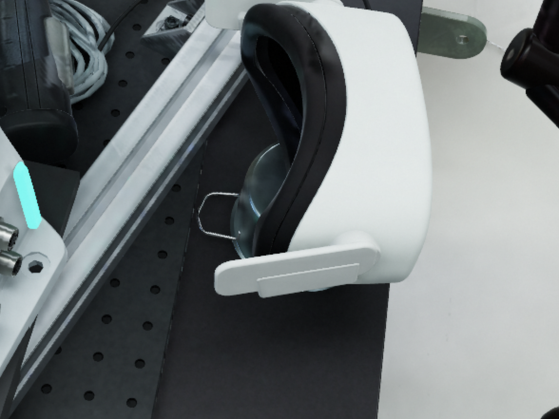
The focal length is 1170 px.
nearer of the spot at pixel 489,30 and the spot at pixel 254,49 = spot at pixel 254,49
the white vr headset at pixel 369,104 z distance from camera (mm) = 637
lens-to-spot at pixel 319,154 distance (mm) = 617
